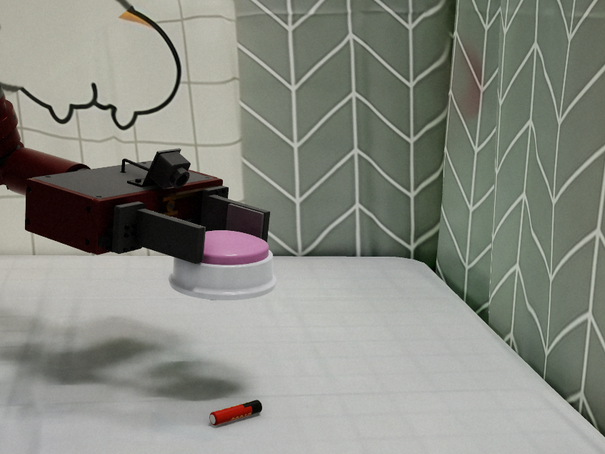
> what is distance between the surface at [304, 312] and the surface at [173, 365]
a) 11.9 centimetres
b) 20.0 centimetres
c) 4.2 centimetres
d) 7.1 centimetres
b) 20.0 centimetres
> Please determine whether the surface at [173, 365] is closer to the camera than the surface at [499, 450].
a) No
b) Yes
a) No
> Please determine whether the surface at [437, 444] is closer to the camera than the surface at [70, 317].
a) No
b) Yes
b) Yes
> Give me the depth of the surface at [224, 421].
a) 186.7 centimetres
b) 116.9 centimetres
c) 73.2 centimetres
c) 73.2 centimetres
> The surface at [304, 312] is how far from the camera?
a) 65.7 centimetres
b) 100.9 centimetres
c) 238.1 centimetres
d) 155.0 centimetres
b) 100.9 centimetres
